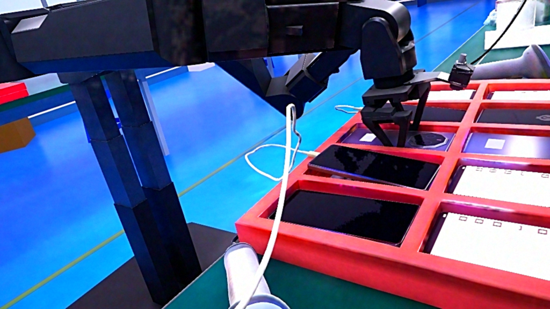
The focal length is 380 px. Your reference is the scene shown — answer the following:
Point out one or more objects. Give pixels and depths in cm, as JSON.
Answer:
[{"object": "white cable", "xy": [281, 204], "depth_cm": 18.5}]

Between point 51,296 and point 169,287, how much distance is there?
901 millimetres

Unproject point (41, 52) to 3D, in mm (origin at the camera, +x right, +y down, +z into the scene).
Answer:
(-343, -149, 561)

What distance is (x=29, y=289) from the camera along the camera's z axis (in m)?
1.73

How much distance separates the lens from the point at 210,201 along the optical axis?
2182 millimetres

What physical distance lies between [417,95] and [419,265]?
29.1cm

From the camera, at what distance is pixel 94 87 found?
0.87 metres

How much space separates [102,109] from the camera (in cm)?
89.5

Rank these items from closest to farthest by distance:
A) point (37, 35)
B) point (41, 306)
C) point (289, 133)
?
point (289, 133)
point (37, 35)
point (41, 306)

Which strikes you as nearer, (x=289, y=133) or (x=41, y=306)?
(x=289, y=133)

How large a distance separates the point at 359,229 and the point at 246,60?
2.278ft

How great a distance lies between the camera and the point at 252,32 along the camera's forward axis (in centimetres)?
47.6

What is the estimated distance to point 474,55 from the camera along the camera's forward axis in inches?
43.54

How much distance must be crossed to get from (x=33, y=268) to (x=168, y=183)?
1.30 metres

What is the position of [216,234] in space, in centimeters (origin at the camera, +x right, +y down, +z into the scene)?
(-22.0, 30.0, 142.9)

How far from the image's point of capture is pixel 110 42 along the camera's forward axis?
1.543ft

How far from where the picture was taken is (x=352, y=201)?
45.6 centimetres

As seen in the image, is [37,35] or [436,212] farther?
[37,35]
